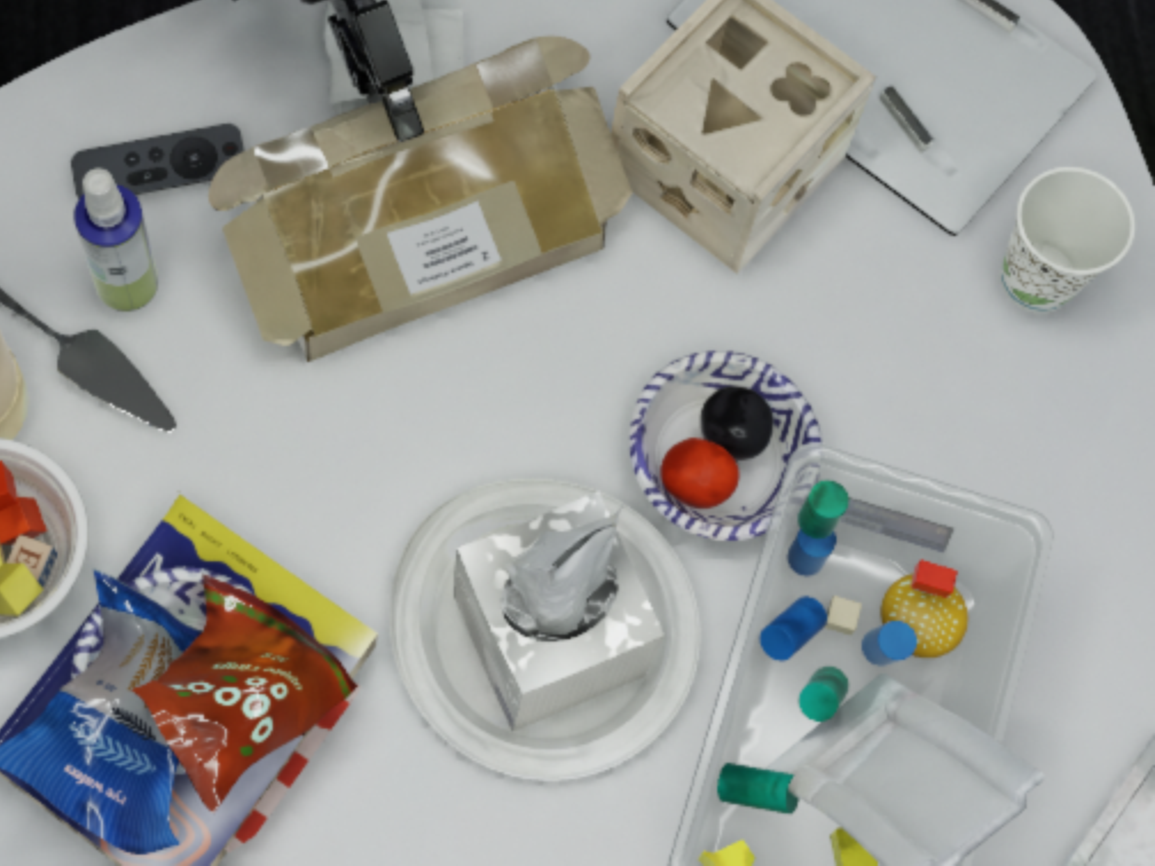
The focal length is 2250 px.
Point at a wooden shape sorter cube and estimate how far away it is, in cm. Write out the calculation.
Location: (725, 166)
Opposite edges: (653, 208), (816, 32)
Apparent span = sqrt((816 - 653)^2 + (208 - 32)^2) = 240 px
Physical span ≈ 19.5 cm
Depth = focal length * physical span / apparent span = 2250 * 19.5 / 240 = 182.8 cm
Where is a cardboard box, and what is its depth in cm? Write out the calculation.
Location: (321, 246)
Opposite edges: (238, 271), (607, 128)
Apparent span = sqrt((607 - 238)^2 + (271 - 128)^2) = 396 px
Physical span ≈ 31.3 cm
Depth = focal length * physical span / apparent span = 2250 * 31.3 / 396 = 177.8 cm
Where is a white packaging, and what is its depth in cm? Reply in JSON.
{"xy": [892, 750], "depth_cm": 159.0}
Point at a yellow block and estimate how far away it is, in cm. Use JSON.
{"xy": [17, 592], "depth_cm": 165.1}
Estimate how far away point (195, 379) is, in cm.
177.9
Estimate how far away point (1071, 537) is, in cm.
173.3
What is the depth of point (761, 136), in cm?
171.6
